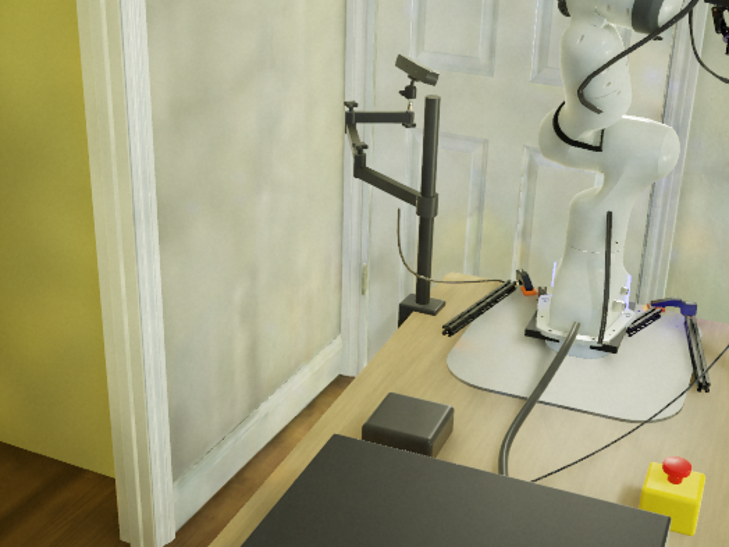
Which lies at a shorter distance from the camera: pixel x=39, y=322 or pixel x=118, y=340? -> pixel x=118, y=340
What's the depth of pixel x=387, y=213 in this frame? -> approximately 3.18 m
Any idea how far pixel x=39, y=322 is from pixel x=387, y=213? -> approximately 1.03 m
How far would I have to move to get from pixel x=4, y=127 to pixel x=46, y=503 in a straight line? -> approximately 0.96 m
